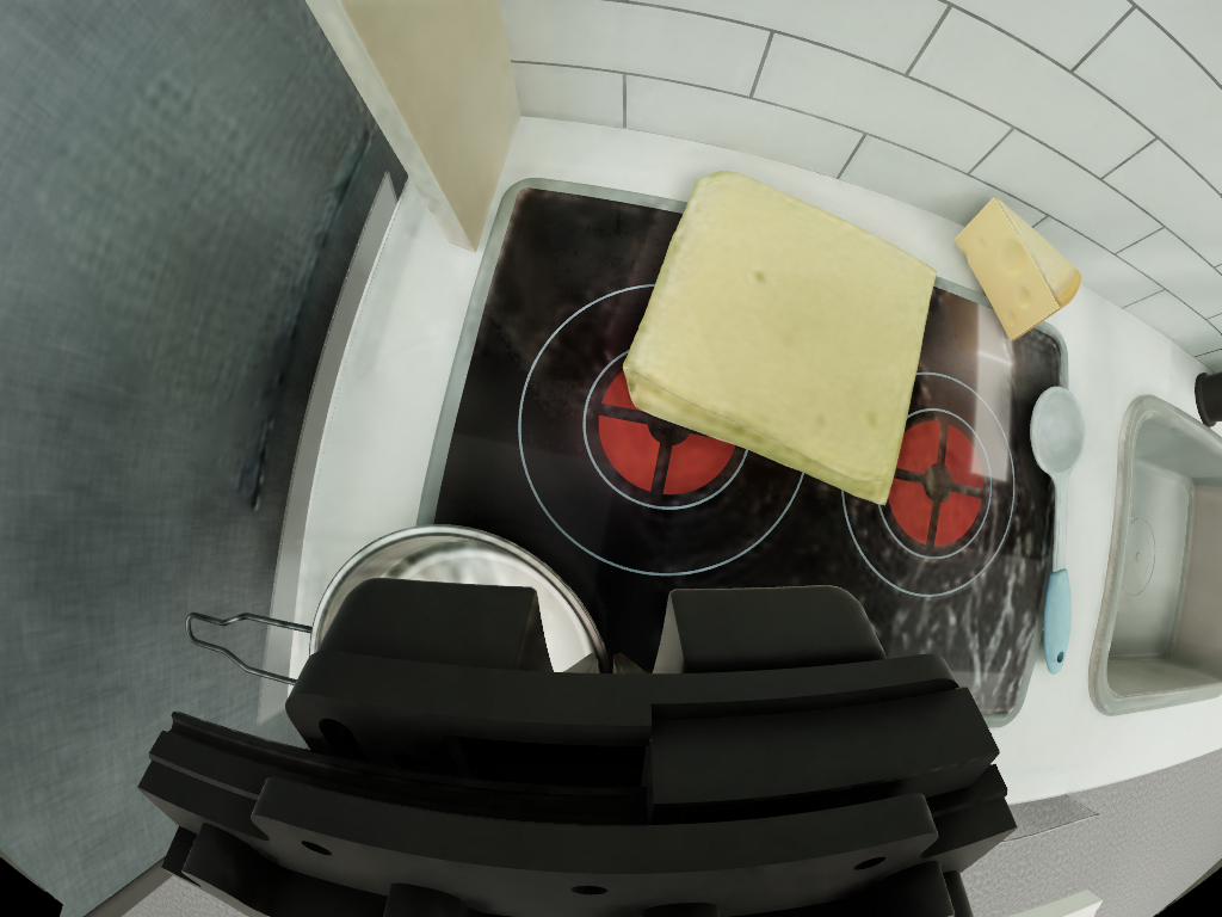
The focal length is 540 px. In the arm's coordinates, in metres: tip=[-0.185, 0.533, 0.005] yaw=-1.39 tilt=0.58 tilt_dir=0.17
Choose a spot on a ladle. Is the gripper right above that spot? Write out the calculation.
Ladle: at (1062, 428)
Spot straight below the gripper: (605, 641)
Gap right in the image ≈ 0.209 m
Gap up in the image ≈ 0.083 m
Image right, in the arm's axes = (cos(yaw), sin(yaw)) = (cos(-1.39), sin(-1.39)) = (0.180, -0.984)
Image up, in the arm's axes = (-sin(yaw), cos(yaw)) = (0.984, 0.180)
Move = gap right · image right + gap up · image up = 0.209 · (0.180, -0.984) + 0.083 · (0.984, 0.180) = (0.119, -0.191) m
Goal = tip + move = (-0.185, 0.533) + (0.119, -0.191) = (-0.066, 0.342) m
Length of the move = √(0.119² + (-0.191)²) = 0.225 m
Lined up (within 0.02 m)? 0.225 ≥ 0.02, so no
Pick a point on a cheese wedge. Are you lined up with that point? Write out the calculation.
Cheese wedge: at (1016, 272)
Spot straight below the gripper: (605, 641)
Gap right in the image ≈ 0.173 m
Gap up in the image ≈ 0.146 m
Image right, in the arm's axes = (cos(yaw), sin(yaw)) = (cos(-1.39), sin(-1.39)) = (0.180, -0.984)
Image up, in the arm's axes = (-sin(yaw), cos(yaw)) = (0.984, 0.180)
Move = gap right · image right + gap up · image up = 0.173 · (0.180, -0.984) + 0.146 · (0.984, 0.180) = (0.175, -0.144) m
Goal = tip + move = (-0.185, 0.533) + (0.175, -0.144) = (-0.010, 0.389) m
Length of the move = √(0.175² + (-0.144)²) = 0.227 m
Lined up (within 0.02 m)? 0.227 ≥ 0.02, so no
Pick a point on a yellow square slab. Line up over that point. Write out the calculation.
Yellow square slab: at (792, 344)
Spot straight below the gripper: (605, 641)
Gap right in the image ≈ 0.066 m
Gap up in the image ≈ 0.108 m
Image right, in the arm's axes = (cos(yaw), sin(yaw)) = (cos(-1.39), sin(-1.39)) = (0.180, -0.984)
Image up, in the arm's axes = (-sin(yaw), cos(yaw)) = (0.984, 0.180)
Move = gap right · image right + gap up · image up = 0.066 · (0.180, -0.984) + 0.108 · (0.984, 0.180) = (0.118, -0.046) m
Goal = tip + move = (-0.185, 0.533) + (0.118, -0.046) = (-0.067, 0.487) m
Length of the move = √(0.118² + (-0.046)²) = 0.127 m
Lined up before moving (within 0.02 m)? 0.127 ≥ 0.02, so no
